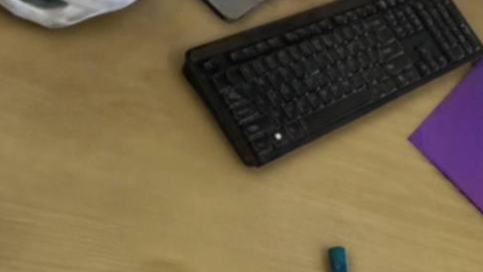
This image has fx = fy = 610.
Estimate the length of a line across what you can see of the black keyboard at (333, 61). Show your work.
True size ≈ 14.2 cm
Edges: (308, 9), (361, 116)
Apparent size = √((361 - 308)² + (116 - 9)²) = 119 px
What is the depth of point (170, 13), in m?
0.67
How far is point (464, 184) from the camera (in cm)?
70.4
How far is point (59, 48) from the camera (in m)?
0.60
